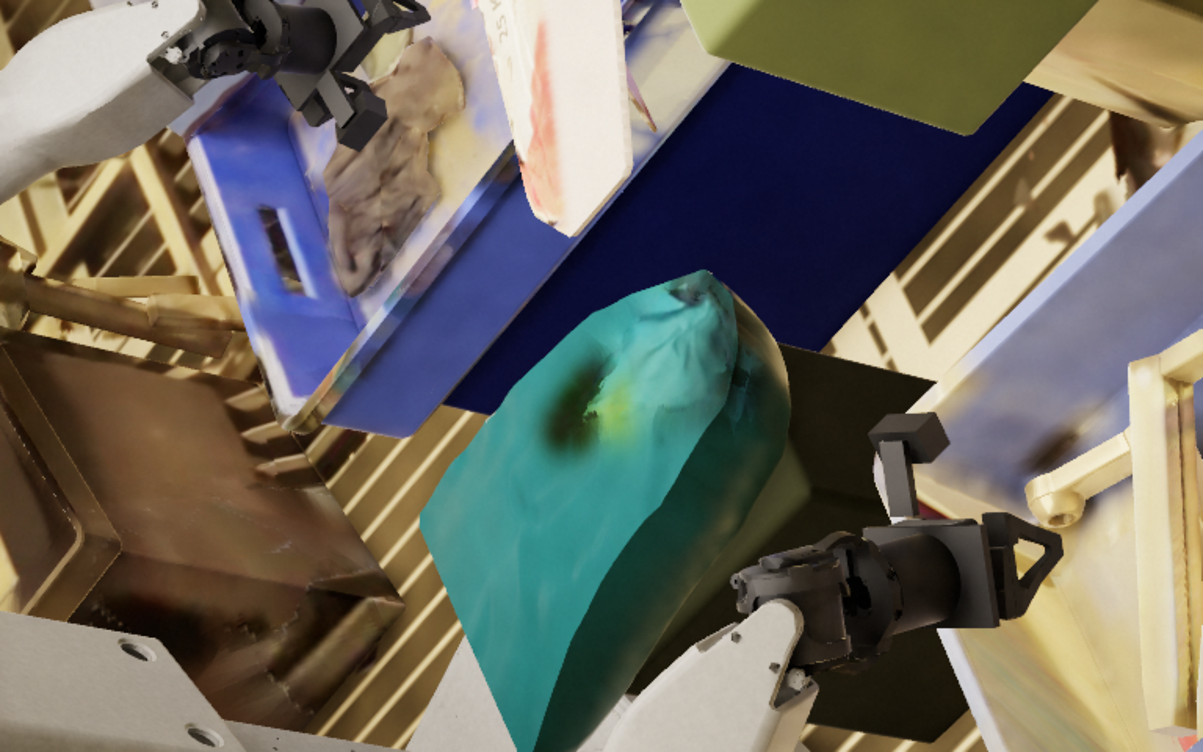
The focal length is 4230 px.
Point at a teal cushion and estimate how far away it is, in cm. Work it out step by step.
Location: (581, 470)
Edge pixels: (477, 663), (737, 296)
Size in the image = sqrt((737 - 477)**2 + (663 - 296)**2) = 450 px
Real size ~ 36.1 cm
Depth = focal length * real size / size in the image = 4230 * 36.1 / 450 = 339.3 cm
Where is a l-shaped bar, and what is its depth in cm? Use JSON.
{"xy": [1105, 464], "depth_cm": 297.0}
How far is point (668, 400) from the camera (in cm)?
316.3
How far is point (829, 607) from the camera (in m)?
2.576
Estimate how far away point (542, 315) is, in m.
3.605
